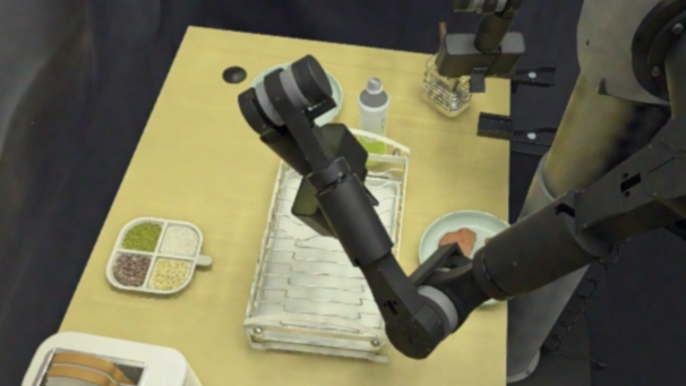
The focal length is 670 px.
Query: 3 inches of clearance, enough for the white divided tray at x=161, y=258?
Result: Nope
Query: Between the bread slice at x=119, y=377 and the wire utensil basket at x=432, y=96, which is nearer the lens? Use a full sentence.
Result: Between the wire utensil basket at x=432, y=96 and the bread slice at x=119, y=377, the one that comes first in depth is the bread slice.
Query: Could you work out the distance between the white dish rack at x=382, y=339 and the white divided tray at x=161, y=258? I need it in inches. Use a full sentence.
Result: The estimated distance from the white divided tray at x=161, y=258 to the white dish rack at x=382, y=339 is 17.6 inches.
